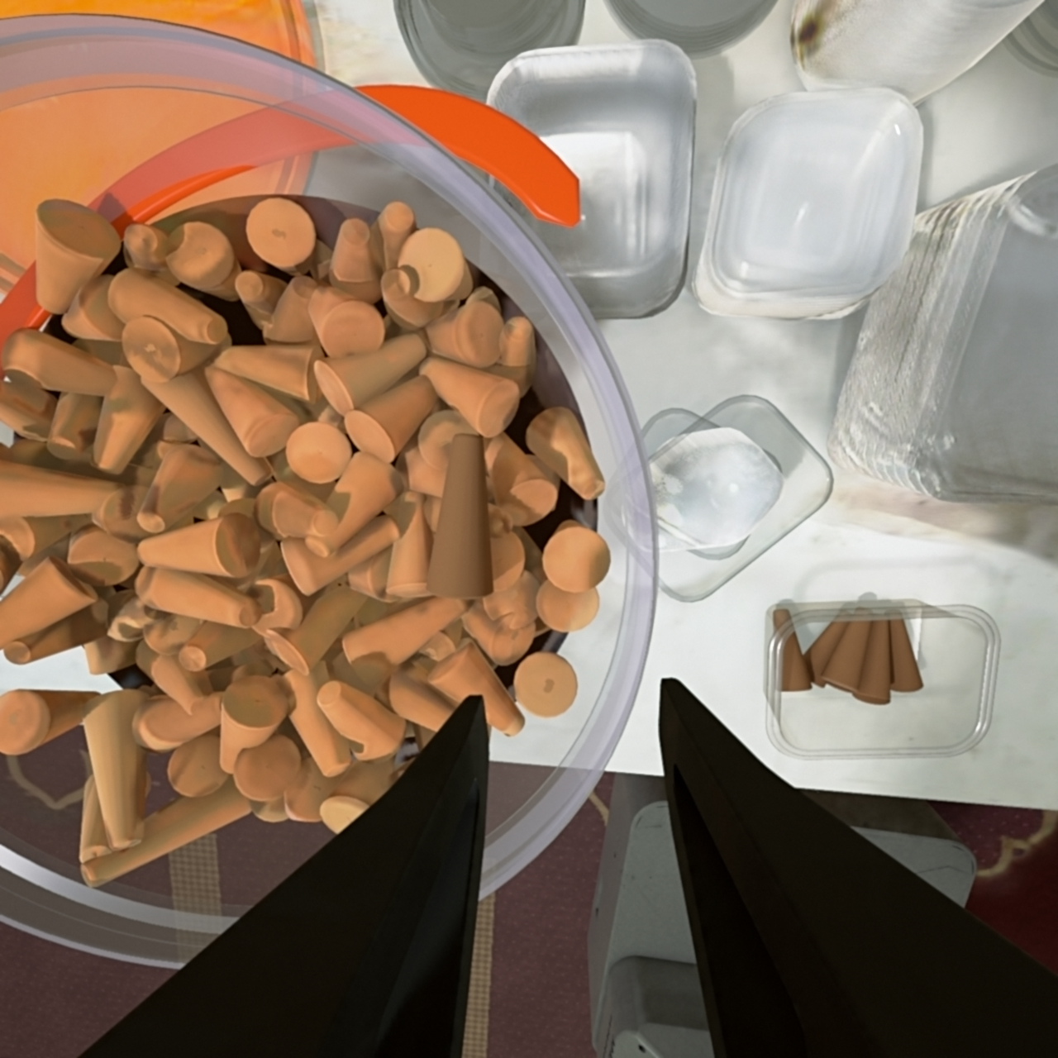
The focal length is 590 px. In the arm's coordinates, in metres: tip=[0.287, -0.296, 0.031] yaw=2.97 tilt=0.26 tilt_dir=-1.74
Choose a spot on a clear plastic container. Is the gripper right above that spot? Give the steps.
Clear plastic container: pixel (755, 476)
Spot straight below the gripper: (568, 615)
Offset right in the picture ≈ 0.082 m
Offset up in the picture ≈ 0.021 m
Picture right, in the arm's axes = (cos(yaw), sin(yaw)) = (cos(2.97), sin(2.97)) = (-0.985, 0.171)
Picture up, in the arm's axes = (-sin(yaw), cos(yaw)) = (-0.171, -0.985)
Move = offset right × picture right + offset up × picture up = 0.082 × (-0.985, 0.171) + 0.021 × (-0.171, -0.985) = (-0.084, -0.007) m
Goal = tip + move = (0.287, -0.296) + (-0.084, -0.007) = (0.203, -0.303) m
Distance to move = √((-0.084)² + (-0.007)²) = 0.084 m
Lined up (within 0.02 m)? 0.084 ≥ 0.02, so no
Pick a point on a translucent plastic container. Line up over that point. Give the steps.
Translucent plastic container: pixel (793, 164)
Spot straight below the gripper: (568, 615)
Offset right in the picture ≈ 0.091 m
Offset up in the picture ≈ 0.140 m
Picture right, in the arm's axes = (cos(yaw), sin(yaw)) = (cos(2.97), sin(2.97)) = (-0.985, 0.171)
Picture up, in the arm's axes = (-sin(yaw), cos(yaw)) = (-0.171, -0.985)
Move = offset right × picture right + offset up × picture up = 0.091 × (-0.985, 0.171) + 0.140 × (-0.171, -0.985) = (-0.114, -0.122) m
Goal = tip + move = (0.287, -0.296) + (-0.114, -0.122) = (0.173, -0.418) m
Distance to move = √((-0.114)² + (-0.122)²) = 0.167 m
Lined up already (within 0.02 m)? 0.167 ≥ 0.02, so no
